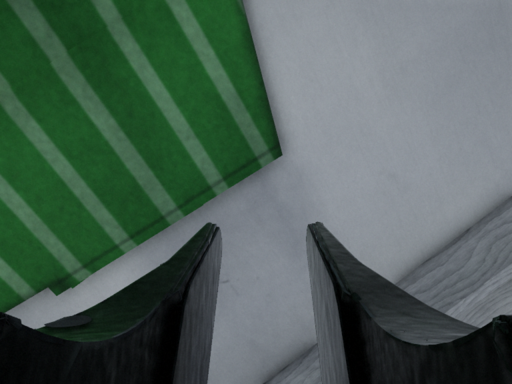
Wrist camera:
1. Distance the end effector must still advance to draw even with the spot at <407, 127>? Answer in a sentence.
In the gripper's forward direction, the gap from the tips to the spot at <407, 127> measures 0.103 meters.
2. What is the lateral distance, with direction, from the gripper tips to the spot at <194, 163>? Answer in a sentence.
The arm's lateral step to align the jaws with the spot at <194, 163> is 0.030 meters to the left.
3. how far is the spot at <273, 377> in front of gripper along the direction its pointing
Answer in a sentence.
In the gripper's forward direction, the gap from the tips to the spot at <273, 377> measures 0.012 meters.
4. How far is it, along the gripper's heading, from the fingertips to the spot at <194, 163>? Answer in a sentence.
Along the gripper's pointing direction, the spot at <194, 163> lies ahead of the fingertips by 0.066 meters.
5. How far should the hand move laterally to line up with the spot at <407, 127>? Answer in a sentence.
The sideways correction needed to align the end effector with the spot at <407, 127> is 0.076 meters to the right.
